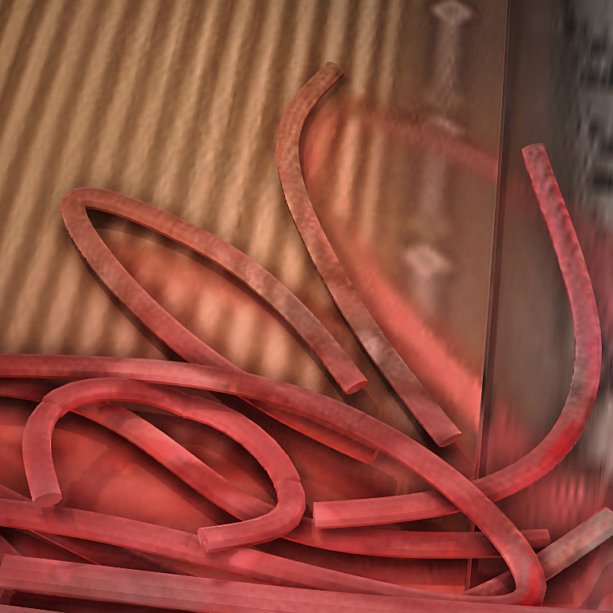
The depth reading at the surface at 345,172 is 449 millimeters.
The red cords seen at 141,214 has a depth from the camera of 432 millimeters.
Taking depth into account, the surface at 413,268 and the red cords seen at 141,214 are 77 millimeters apart.
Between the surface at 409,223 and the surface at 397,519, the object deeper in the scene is the surface at 409,223.
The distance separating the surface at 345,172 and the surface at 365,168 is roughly 6 millimeters.
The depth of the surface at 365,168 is 450 millimeters.
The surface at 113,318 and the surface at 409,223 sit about 88 millimeters from each other.
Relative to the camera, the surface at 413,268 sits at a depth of 430 millimeters.
